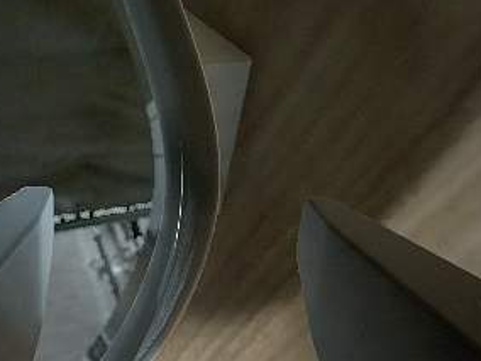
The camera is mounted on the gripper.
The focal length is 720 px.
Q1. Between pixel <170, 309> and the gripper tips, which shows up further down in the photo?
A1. pixel <170, 309>

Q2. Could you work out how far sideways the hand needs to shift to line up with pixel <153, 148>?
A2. 0.3cm left

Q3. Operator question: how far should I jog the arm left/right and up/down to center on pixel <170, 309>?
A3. 0.0cm left; 1.9cm down

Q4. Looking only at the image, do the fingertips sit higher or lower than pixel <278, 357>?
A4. higher

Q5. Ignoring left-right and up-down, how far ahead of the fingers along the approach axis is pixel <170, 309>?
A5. roughly 0.5cm

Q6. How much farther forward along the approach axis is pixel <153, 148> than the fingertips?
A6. roughly 1.2cm

